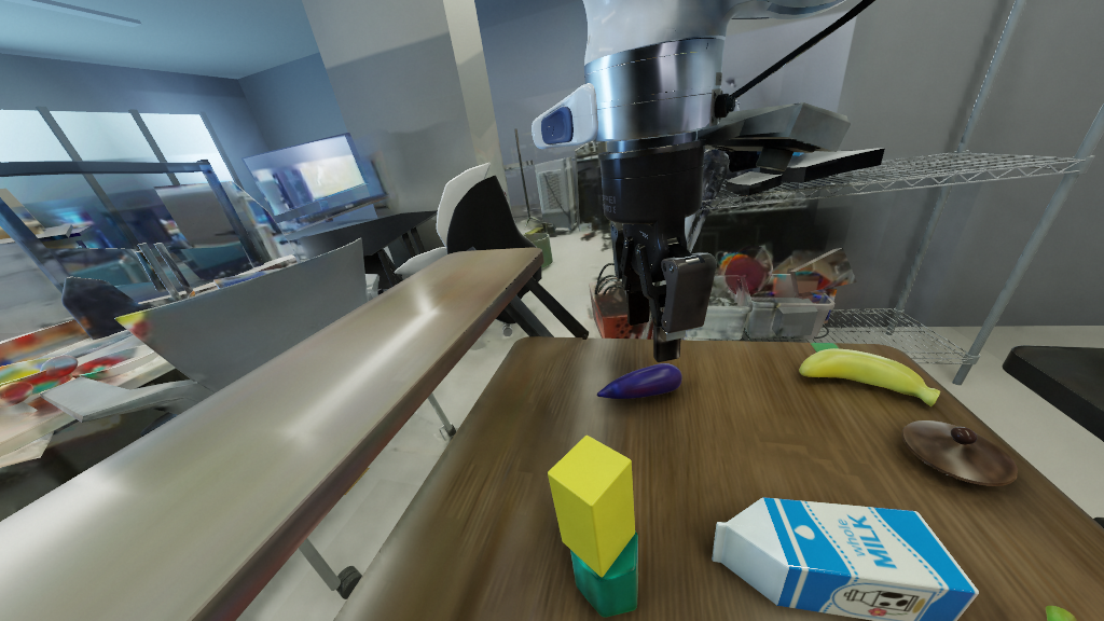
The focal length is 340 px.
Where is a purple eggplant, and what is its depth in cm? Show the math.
Location: (634, 384)
Edges: (598, 391), (681, 374)
Span in the image = sqrt((681 - 598)^2 + (391 - 374)^2) = 85 px
True span ≈ 8.5 cm
Distance from the camera = focal length * true span / span in the image = 340 * 8.5 / 85 = 34.0 cm
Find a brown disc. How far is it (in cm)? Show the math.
Location: (937, 444)
Edges: (952, 476), (968, 428)
Span in the image = sqrt((968 - 952)^2 + (476 - 428)^2) = 51 px
True span ≈ 3.6 cm
Distance from the camera = focal length * true span / span in the image = 340 * 3.6 / 51 = 24.0 cm
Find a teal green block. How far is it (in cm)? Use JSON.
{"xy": [624, 584], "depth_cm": 18.2}
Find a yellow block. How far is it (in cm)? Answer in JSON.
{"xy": [593, 497], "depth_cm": 15.4}
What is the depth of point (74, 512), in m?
0.146
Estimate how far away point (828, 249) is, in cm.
143.5
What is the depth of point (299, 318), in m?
0.736
